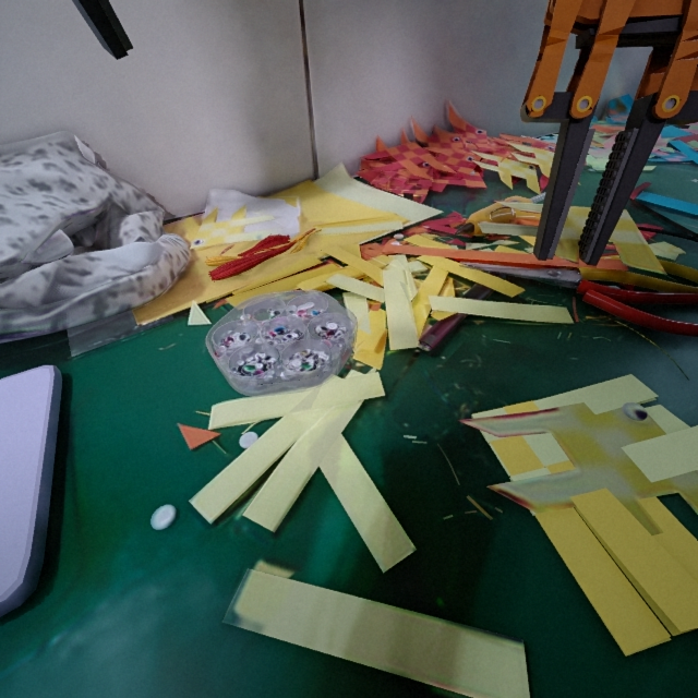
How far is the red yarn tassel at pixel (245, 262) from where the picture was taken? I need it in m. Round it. 0.33
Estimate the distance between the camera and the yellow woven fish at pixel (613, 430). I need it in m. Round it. 0.18
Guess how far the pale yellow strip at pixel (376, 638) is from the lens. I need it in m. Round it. 0.12
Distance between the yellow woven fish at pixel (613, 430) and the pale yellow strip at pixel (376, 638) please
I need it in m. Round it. 0.15
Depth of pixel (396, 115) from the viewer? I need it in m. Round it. 0.54
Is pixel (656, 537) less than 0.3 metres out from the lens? Yes
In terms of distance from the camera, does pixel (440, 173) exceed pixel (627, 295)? Yes
